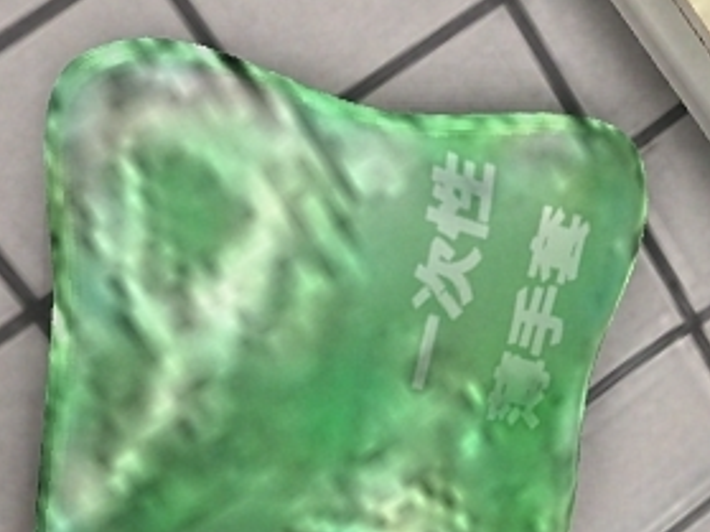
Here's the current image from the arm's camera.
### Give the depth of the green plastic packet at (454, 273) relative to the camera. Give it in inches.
approximately 10.8 in

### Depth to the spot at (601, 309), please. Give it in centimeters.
approximately 28.6 cm

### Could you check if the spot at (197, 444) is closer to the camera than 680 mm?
yes

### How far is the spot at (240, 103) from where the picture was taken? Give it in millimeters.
approximately 263 mm

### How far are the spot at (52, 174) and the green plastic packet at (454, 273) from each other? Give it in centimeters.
approximately 6.8 cm

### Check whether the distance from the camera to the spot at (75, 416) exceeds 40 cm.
no

